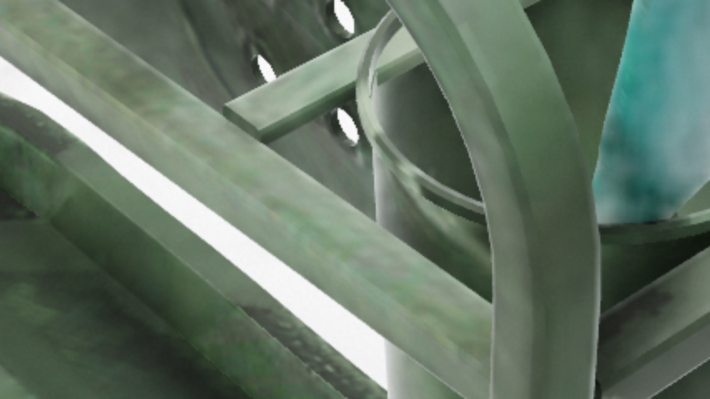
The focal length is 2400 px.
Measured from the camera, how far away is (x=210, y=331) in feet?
1.948

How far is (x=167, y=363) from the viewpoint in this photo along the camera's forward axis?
1.949 feet

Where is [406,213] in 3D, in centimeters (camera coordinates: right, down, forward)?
(0.8, 0.2, 35.9)

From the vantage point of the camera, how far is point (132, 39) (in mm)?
553

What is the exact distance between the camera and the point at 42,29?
1.276 ft

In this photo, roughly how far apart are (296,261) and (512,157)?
69 mm

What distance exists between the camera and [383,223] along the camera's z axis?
0.372 m

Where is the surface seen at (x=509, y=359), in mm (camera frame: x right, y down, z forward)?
(20, 21, 308)

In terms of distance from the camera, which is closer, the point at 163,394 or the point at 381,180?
the point at 381,180

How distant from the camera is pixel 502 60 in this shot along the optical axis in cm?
28.8

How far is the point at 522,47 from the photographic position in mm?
289

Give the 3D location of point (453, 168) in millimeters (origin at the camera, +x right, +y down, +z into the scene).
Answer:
(17, -5, 411)

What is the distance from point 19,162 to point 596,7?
278 millimetres

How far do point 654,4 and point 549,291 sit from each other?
57mm

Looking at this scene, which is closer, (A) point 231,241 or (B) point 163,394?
(B) point 163,394

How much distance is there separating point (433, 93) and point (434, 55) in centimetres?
10.5

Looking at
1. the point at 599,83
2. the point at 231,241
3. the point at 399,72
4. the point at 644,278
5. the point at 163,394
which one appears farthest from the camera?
the point at 231,241

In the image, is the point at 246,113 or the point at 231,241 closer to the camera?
the point at 246,113

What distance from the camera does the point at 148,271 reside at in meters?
0.609

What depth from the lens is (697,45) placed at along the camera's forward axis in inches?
10.17

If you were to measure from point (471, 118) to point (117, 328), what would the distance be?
0.325m

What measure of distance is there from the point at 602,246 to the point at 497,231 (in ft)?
0.153

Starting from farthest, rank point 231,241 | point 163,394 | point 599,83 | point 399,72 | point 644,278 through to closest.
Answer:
point 231,241
point 163,394
point 599,83
point 399,72
point 644,278
